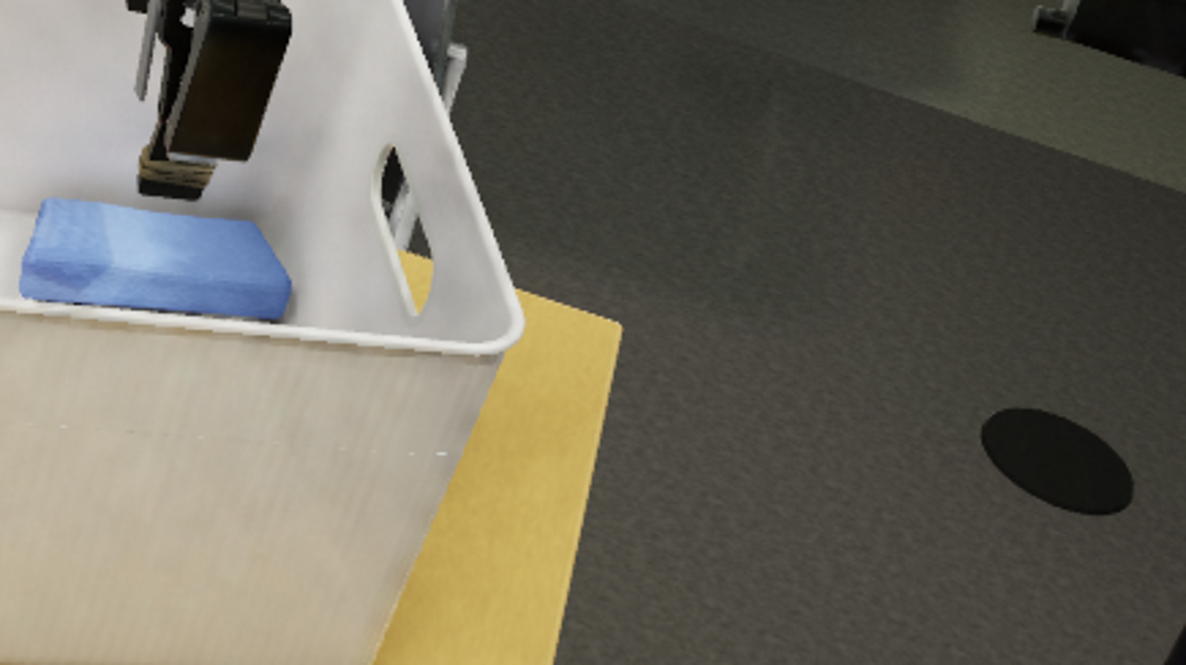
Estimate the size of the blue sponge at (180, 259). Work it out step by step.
Physical span ≈ 11.0 cm
Edge pixels: (27, 247), (283, 268)
Span in pixels = √((283 − 27)² + (268 − 247)²) = 257 px
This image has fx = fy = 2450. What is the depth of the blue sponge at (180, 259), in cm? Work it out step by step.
Depth = focal length × physical span ÷ span in pixels = 2450 × 11.0 ÷ 257 = 104.9 cm
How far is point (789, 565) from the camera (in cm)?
276.2
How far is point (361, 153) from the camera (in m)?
1.020
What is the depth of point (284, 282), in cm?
105.7
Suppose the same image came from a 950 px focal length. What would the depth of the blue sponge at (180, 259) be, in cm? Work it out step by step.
Depth = focal length × physical span ÷ span in pixels = 950 × 11.0 ÷ 257 = 40.7 cm
